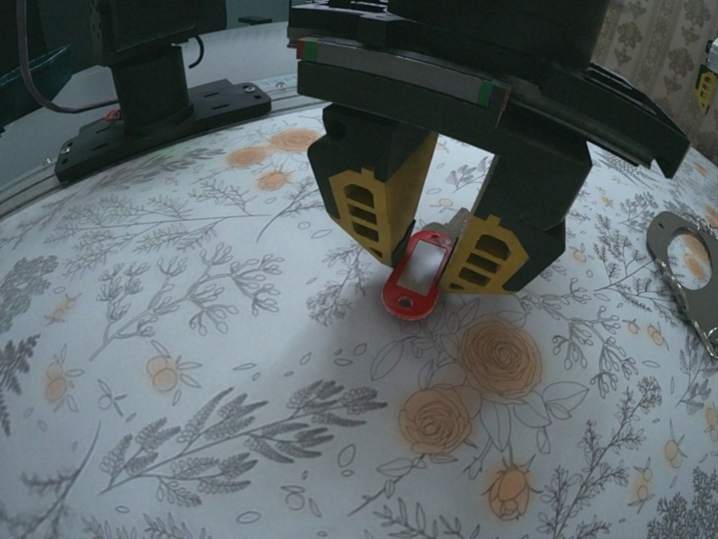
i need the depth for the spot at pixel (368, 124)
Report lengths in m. Roughly 0.080 m
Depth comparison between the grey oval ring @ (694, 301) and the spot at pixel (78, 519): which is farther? The grey oval ring @ (694, 301)
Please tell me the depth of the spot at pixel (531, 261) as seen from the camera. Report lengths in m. Roughly 0.087 m
